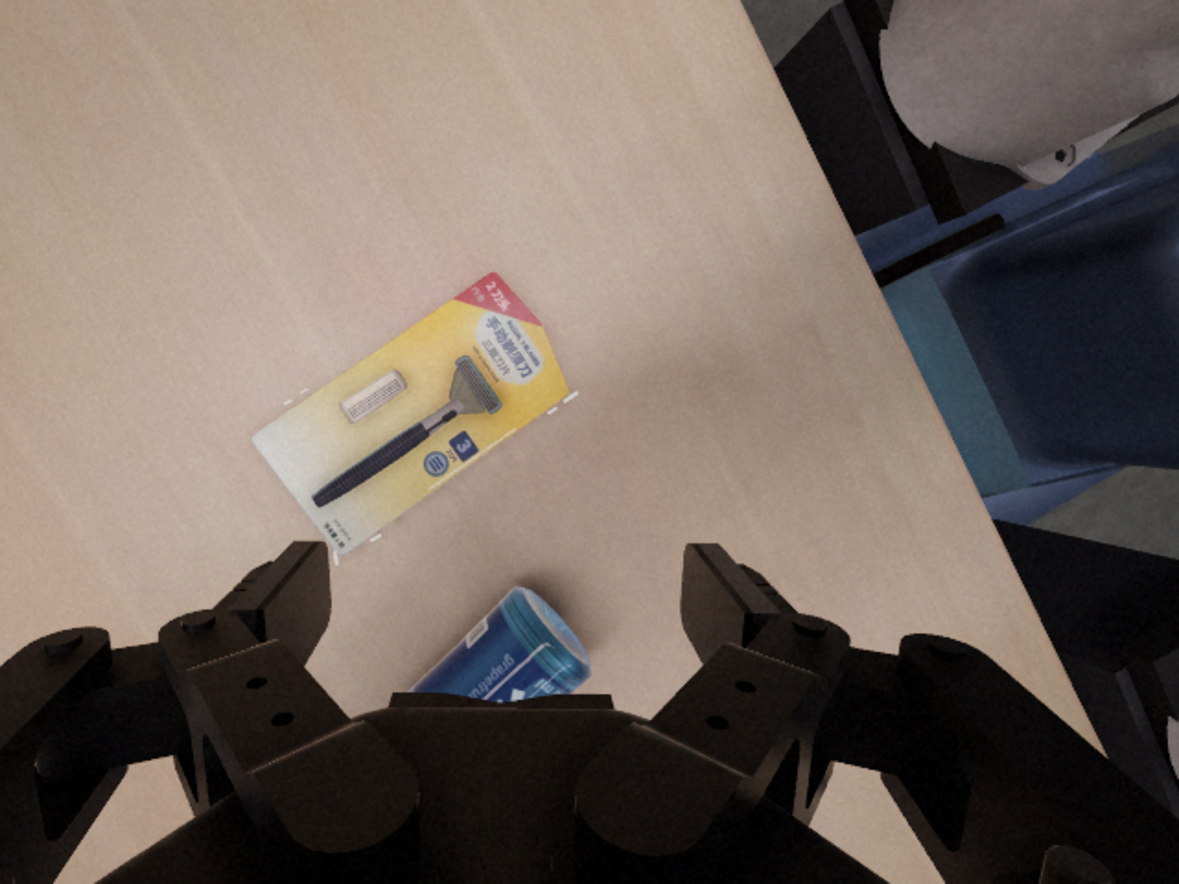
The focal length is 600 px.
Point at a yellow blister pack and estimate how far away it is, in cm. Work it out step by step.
Location: (483, 358)
Opposite edges: (294, 500), (543, 329)
Span in pixels = √((543 - 294)² + (500 - 329)²) = 302 px
Actual span ≈ 18.8 cm
Distance from the camera = focal length × actual span / span in pixels = 600 × 18.8 / 302 = 37.4 cm
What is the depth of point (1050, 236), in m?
0.485
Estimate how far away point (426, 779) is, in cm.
6.8
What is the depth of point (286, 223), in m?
0.363
